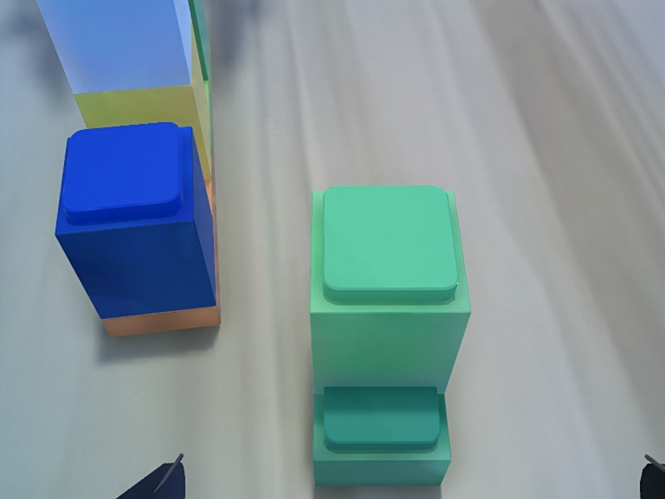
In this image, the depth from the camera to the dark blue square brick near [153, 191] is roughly 15.5 cm.
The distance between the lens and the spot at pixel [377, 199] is 14.2 cm.
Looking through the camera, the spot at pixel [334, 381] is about 15.6 cm away.
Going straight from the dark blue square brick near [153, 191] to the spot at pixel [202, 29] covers 10.5 cm.
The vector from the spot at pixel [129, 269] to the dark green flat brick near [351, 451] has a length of 7.0 cm.
